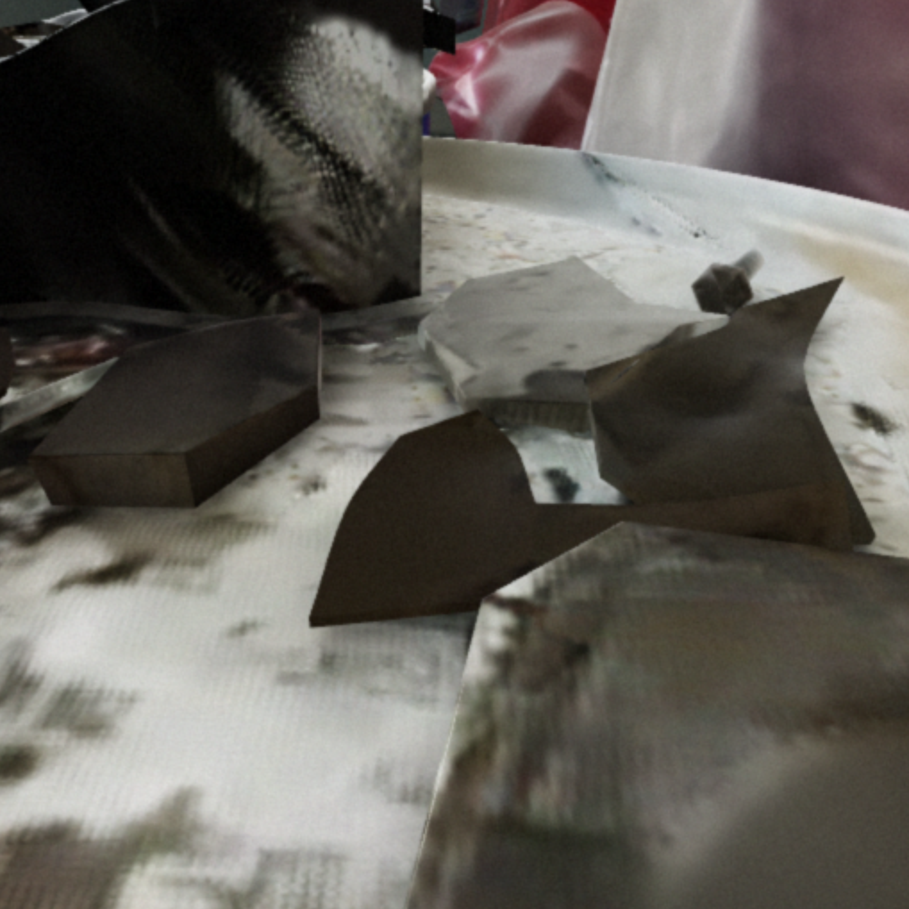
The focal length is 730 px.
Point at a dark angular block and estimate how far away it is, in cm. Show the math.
Location: (147, 434)
Edges: (28, 461), (321, 386)
Size in the image = √((321 − 28)² + (461 − 386)²) = 302 px
Actual size ≈ 5.6 cm
Distance = focal length × actual size ÷ size in the image = 730 × 5.6 ÷ 302 = 13.5 cm
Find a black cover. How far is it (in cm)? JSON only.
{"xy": [147, 104], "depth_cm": 18.3}
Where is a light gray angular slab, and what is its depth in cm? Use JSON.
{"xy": [492, 336], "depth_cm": 18.1}
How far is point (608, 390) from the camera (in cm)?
15.4
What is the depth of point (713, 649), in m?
0.079
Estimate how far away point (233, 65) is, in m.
0.175
